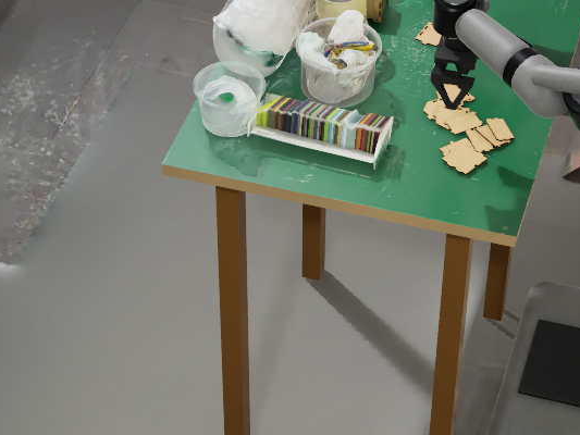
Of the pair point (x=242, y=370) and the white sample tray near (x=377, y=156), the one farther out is point (x=242, y=370).
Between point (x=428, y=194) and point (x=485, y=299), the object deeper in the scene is point (x=485, y=299).
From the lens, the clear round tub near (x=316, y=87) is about 304cm away.
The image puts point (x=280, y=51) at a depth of 303cm.
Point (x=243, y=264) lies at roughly 324cm from the camera.
